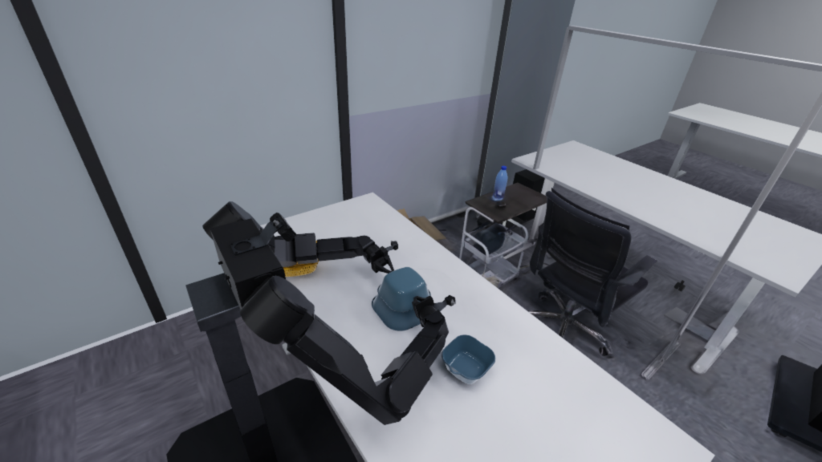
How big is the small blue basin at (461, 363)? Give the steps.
Real size ~ 15.4 cm
Edges: (451, 341), (484, 374)
Size in the image = sqrt((484 - 451)**2 + (374 - 341)**2) = 47 px
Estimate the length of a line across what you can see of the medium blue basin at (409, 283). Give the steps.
Real size ~ 16.1 cm
Edges: (385, 302), (420, 276)
Size in the image = sqrt((420 - 385)**2 + (302 - 276)**2) = 44 px
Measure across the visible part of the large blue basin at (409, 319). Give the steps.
Real size ~ 19.5 cm
Edges: (371, 306), (417, 325)
Size in the image = sqrt((417 - 371)**2 + (325 - 306)**2) = 50 px
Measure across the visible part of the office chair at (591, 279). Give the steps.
Real size ~ 57.0 cm
Edges: (533, 251), (630, 298)
Size in the image = sqrt((630 - 533)**2 + (298 - 251)**2) = 108 px
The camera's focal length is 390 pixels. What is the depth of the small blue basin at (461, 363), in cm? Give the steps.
Depth = focal length * real size / size in the image = 390 * 15.4 / 47 = 127.8 cm
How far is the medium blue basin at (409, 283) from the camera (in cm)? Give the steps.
Depth = focal length * real size / size in the image = 390 * 16.1 / 44 = 142.7 cm
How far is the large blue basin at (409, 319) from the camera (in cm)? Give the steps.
Depth = focal length * real size / size in the image = 390 * 19.5 / 50 = 152.1 cm
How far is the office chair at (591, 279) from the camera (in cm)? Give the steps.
Depth = focal length * real size / size in the image = 390 * 57.0 / 108 = 205.8 cm
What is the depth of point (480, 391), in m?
1.236
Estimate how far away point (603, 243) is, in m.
1.871
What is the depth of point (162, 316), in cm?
238.0
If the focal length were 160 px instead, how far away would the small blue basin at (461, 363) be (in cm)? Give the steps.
Depth = focal length * real size / size in the image = 160 * 15.4 / 47 = 52.4 cm
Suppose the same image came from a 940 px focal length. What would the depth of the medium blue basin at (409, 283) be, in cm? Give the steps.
Depth = focal length * real size / size in the image = 940 * 16.1 / 44 = 344.0 cm
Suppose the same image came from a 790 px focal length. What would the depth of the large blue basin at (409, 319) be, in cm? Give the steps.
Depth = focal length * real size / size in the image = 790 * 19.5 / 50 = 308.1 cm
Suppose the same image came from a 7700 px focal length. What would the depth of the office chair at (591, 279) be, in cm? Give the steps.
Depth = focal length * real size / size in the image = 7700 * 57.0 / 108 = 4063.9 cm
